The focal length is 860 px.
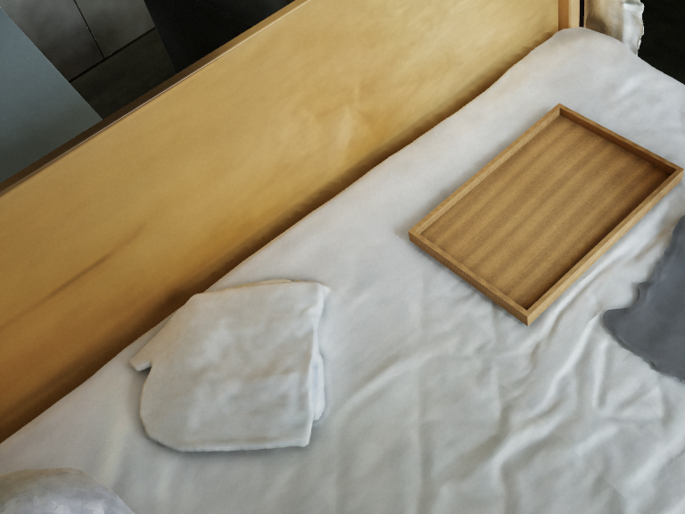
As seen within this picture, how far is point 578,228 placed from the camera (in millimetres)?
1357

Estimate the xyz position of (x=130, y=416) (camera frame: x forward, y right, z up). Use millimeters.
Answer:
(1321, -324, -243)

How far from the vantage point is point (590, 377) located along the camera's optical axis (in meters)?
1.209

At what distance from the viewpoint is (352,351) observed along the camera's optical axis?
1.314 meters

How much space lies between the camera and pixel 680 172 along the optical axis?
53.71 inches

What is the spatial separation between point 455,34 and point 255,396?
739mm

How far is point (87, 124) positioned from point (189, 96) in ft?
0.925

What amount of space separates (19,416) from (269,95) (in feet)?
2.193

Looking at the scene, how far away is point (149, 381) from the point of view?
52.11 inches

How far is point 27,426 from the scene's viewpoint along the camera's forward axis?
4.458ft

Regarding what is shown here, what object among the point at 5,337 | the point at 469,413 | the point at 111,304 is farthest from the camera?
the point at 111,304

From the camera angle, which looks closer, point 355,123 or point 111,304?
point 111,304

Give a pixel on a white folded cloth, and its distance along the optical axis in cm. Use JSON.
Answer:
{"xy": [199, 386], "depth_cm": 128.9}

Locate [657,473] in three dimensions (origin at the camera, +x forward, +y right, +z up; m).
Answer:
(1.118, 0.408, -0.280)

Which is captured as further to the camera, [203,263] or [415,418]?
[203,263]

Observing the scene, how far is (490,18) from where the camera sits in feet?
5.166

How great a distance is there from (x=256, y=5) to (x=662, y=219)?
0.752m

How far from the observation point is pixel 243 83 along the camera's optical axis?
1.311 m

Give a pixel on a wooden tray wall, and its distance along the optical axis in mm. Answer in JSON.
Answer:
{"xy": [612, 234], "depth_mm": 1318}
